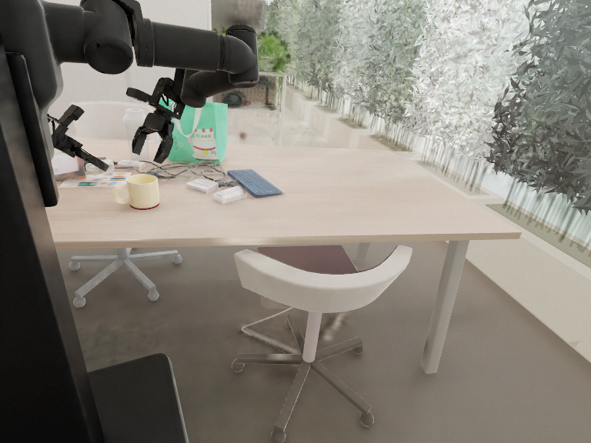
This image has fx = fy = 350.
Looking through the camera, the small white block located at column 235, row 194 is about 1.26 m away.
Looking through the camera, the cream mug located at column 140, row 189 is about 1.09 m away.
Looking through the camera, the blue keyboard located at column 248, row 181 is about 1.39 m away.
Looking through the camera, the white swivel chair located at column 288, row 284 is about 0.97 m away.
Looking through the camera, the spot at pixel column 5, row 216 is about 0.51 m away.
